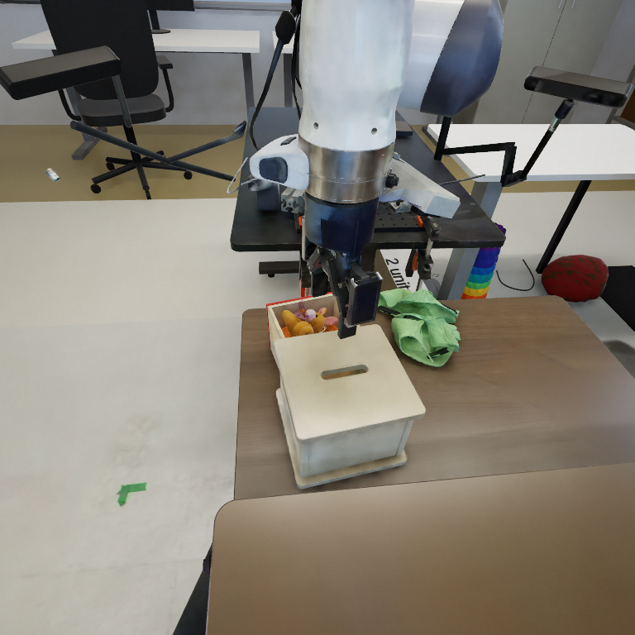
The camera is separated from the green cloth @ (419, 325) by 0.663 m.
The camera is separated from the orange stuffed animal @ (308, 323) by 0.569 m.
The camera is separated from the surface at (538, 422) by 0.560 m.
